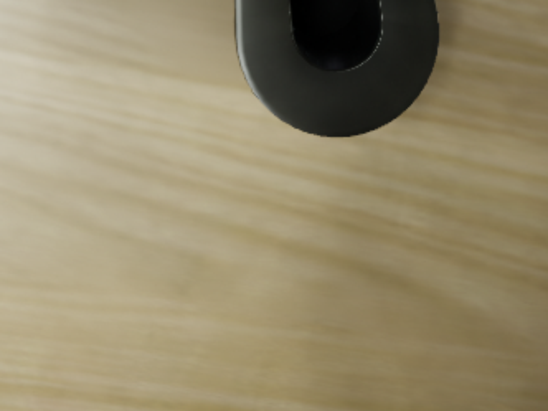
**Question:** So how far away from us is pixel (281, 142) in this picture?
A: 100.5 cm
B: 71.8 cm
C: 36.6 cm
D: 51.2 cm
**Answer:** D: 51.2 cm

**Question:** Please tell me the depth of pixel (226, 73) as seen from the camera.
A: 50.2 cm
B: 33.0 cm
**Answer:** A: 50.2 cm

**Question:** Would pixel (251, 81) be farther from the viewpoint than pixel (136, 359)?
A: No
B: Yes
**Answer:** A: No

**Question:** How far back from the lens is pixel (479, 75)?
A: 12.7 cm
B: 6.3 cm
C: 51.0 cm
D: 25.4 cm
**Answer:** C: 51.0 cm

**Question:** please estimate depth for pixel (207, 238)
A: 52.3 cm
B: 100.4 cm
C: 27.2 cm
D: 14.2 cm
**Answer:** A: 52.3 cm

